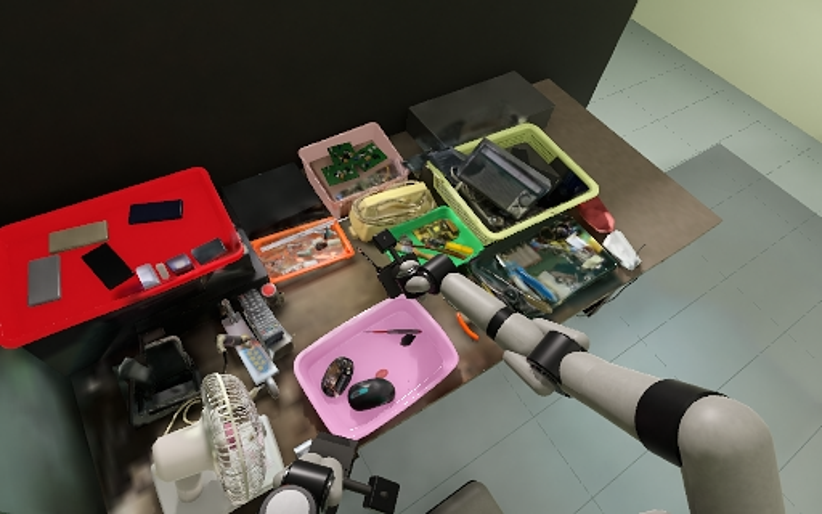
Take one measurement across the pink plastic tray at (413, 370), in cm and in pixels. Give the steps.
True size ≈ 31.4 cm
Opposite edges: (314, 406), (438, 323)
Apparent size = √((438 − 314)² + (406 − 323)²) = 149 px
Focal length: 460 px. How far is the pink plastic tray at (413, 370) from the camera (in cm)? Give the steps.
Depth = focal length × true size ÷ apparent size = 460 × 31.4 ÷ 149 = 96.9 cm
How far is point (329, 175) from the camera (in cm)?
121.7
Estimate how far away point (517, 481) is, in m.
1.552
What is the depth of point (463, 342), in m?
1.055
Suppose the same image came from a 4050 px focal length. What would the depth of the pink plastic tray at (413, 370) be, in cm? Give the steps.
Depth = focal length × true size ÷ apparent size = 4050 × 31.4 ÷ 149 = 853.5 cm
